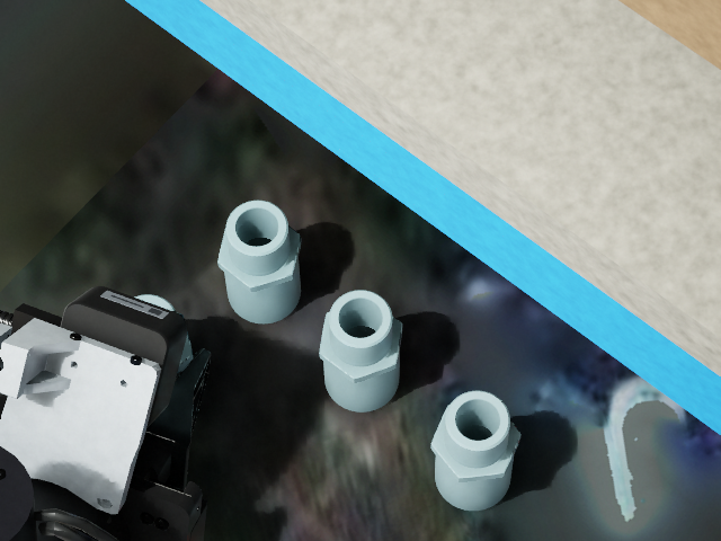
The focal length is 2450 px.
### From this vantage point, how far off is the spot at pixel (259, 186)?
41.8 inches

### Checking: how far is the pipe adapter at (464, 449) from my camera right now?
37.2 inches

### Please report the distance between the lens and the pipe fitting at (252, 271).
39.1 inches

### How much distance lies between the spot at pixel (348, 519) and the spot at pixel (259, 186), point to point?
6.2 inches

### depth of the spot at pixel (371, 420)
40.0 inches

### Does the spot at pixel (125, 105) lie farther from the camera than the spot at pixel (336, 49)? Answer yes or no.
Yes

